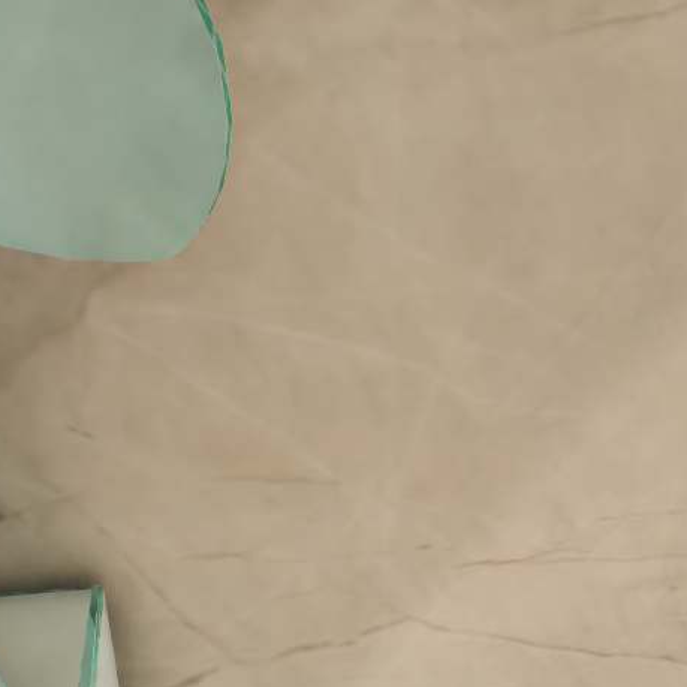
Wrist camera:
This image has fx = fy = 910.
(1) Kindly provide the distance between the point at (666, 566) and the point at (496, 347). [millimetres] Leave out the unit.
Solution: 64
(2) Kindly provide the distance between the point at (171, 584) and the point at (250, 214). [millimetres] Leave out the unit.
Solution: 74
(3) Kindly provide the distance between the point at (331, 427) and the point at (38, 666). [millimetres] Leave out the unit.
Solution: 65
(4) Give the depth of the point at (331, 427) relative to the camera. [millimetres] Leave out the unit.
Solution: 162
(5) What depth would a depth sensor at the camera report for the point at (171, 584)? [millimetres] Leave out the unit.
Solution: 170
